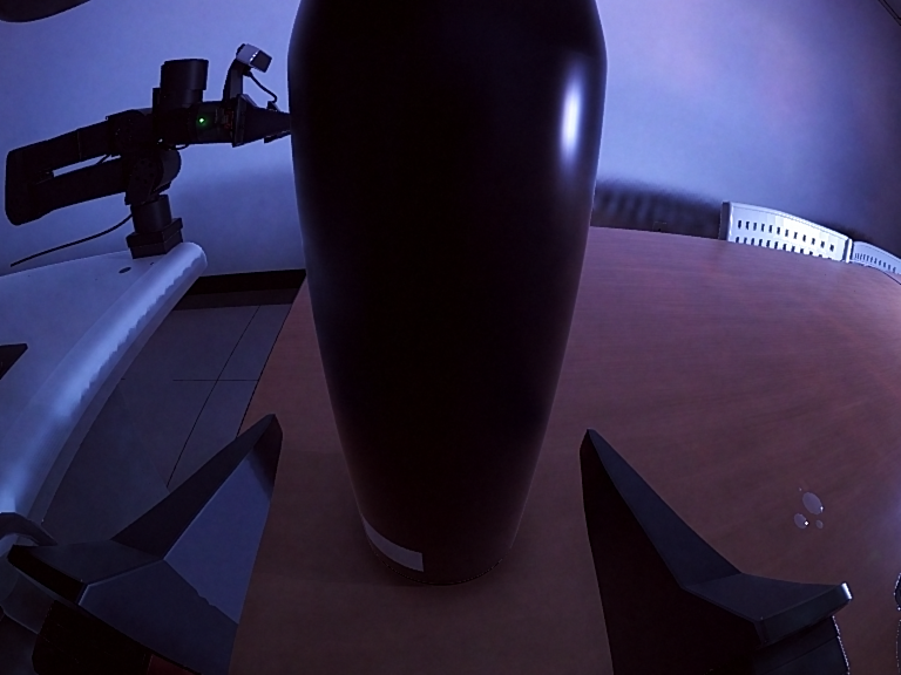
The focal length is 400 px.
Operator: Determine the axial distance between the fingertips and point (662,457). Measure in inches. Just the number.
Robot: 1.9
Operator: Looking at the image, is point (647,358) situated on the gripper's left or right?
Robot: right
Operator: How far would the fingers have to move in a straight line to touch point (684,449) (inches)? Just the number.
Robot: 6.4
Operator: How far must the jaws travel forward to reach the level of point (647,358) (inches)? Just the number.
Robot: 5.6
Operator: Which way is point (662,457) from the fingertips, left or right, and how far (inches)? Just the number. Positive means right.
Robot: +4.6
